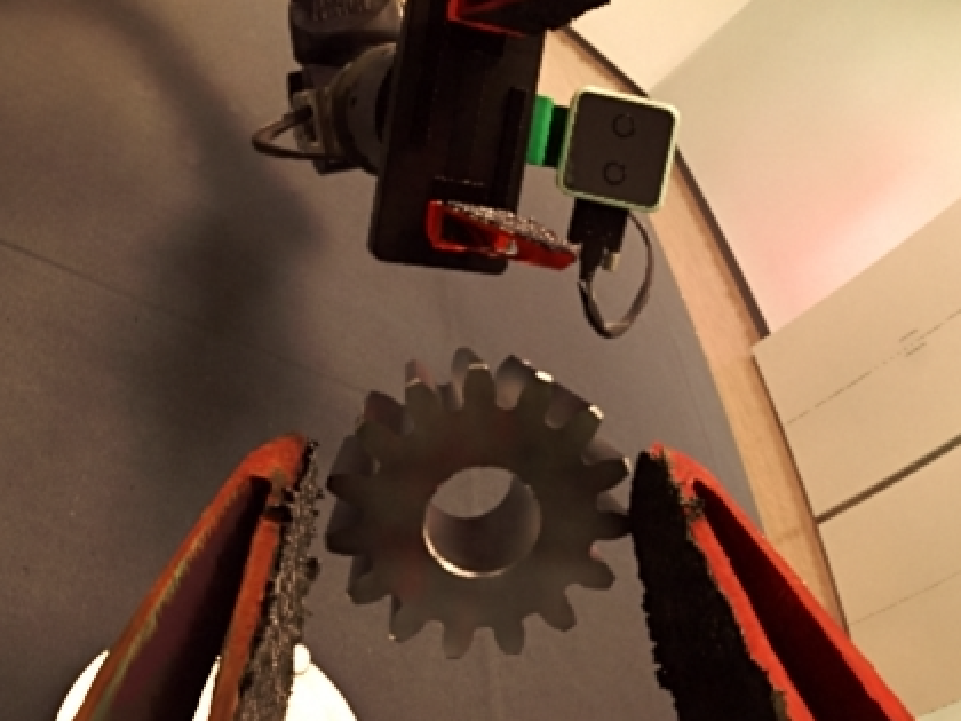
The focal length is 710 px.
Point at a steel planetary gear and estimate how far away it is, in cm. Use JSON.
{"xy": [550, 525], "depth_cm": 9.1}
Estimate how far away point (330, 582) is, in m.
0.318
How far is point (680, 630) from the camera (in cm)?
7.0
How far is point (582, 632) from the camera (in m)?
0.406
